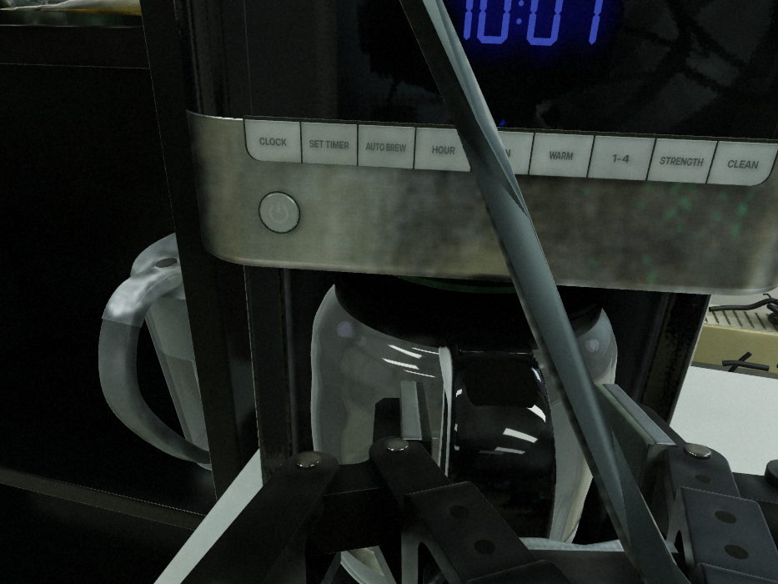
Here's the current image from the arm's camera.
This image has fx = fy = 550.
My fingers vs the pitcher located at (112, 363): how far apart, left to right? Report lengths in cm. left by 26.0
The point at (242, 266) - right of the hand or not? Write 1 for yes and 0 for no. 0
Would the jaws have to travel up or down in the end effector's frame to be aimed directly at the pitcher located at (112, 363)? down
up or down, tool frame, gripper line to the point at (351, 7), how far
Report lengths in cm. up by 11.0
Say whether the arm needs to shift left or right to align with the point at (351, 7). left
